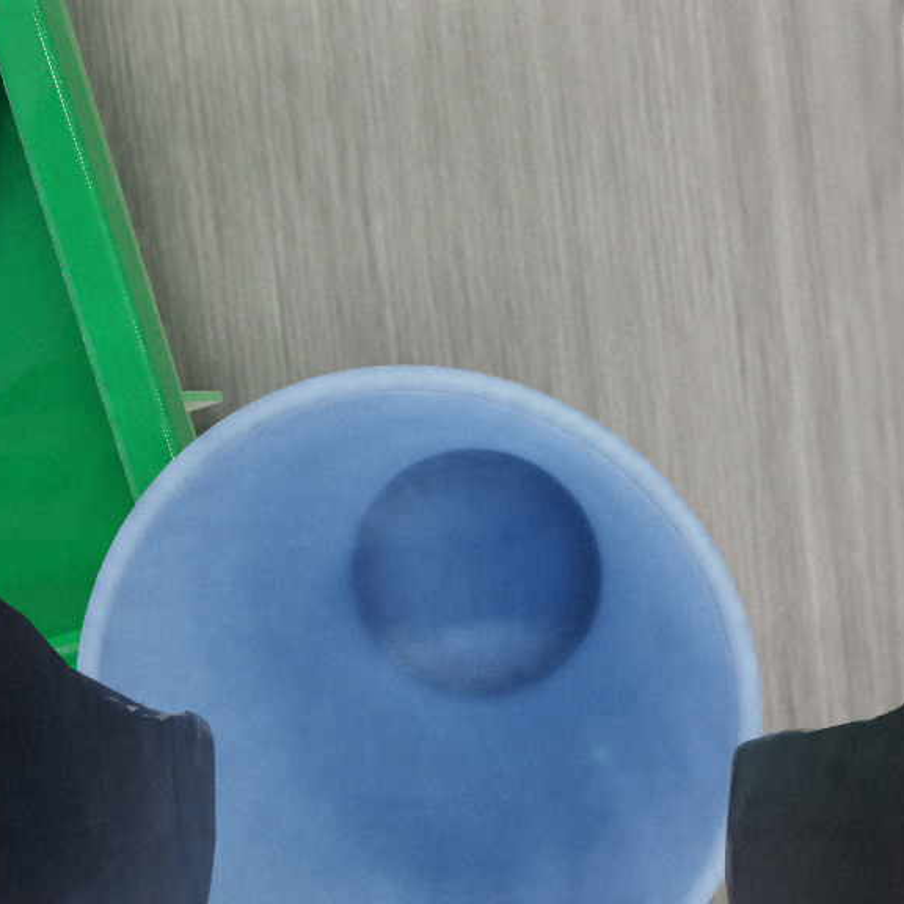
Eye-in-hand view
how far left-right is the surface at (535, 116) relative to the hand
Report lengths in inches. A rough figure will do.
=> right 1 inch
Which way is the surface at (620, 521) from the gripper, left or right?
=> right
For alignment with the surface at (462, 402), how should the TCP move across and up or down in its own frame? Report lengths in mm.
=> right 3 millimeters, down 13 millimeters
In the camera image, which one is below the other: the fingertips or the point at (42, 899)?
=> the point at (42, 899)
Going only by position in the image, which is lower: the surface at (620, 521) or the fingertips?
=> the fingertips
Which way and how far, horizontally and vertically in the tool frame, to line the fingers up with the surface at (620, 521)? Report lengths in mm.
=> right 32 millimeters, down 47 millimeters
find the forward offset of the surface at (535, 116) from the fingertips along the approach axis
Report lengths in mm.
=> 214 millimeters
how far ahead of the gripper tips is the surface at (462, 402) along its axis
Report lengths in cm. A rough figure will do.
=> 8 centimeters
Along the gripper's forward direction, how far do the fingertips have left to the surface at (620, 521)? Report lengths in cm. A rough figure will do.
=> 11 centimeters
